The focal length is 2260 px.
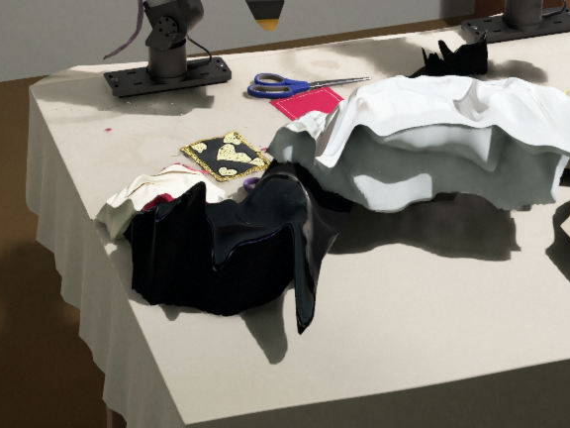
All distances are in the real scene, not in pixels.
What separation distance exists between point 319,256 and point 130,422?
1.158ft

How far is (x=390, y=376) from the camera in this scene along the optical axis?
2926 millimetres

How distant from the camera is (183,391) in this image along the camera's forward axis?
289.2 cm

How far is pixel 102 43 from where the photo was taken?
17.380 ft

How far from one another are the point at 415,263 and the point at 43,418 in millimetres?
1164

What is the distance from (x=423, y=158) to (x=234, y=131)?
1.332 ft

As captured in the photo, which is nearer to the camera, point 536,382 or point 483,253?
point 536,382

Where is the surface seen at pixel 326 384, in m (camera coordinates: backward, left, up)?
(-2.909, -0.053, -0.219)

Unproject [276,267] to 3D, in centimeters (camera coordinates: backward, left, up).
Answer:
(-304.9, 1.1, -7.1)

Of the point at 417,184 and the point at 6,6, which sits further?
the point at 6,6

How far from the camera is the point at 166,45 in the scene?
355.7 cm

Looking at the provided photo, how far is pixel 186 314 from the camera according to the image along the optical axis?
120.03 inches

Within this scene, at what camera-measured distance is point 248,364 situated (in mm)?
2948

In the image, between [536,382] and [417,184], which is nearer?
[536,382]

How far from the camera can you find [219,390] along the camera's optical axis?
113.97 inches

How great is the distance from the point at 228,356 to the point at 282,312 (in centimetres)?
12.8

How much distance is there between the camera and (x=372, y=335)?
9.873 feet
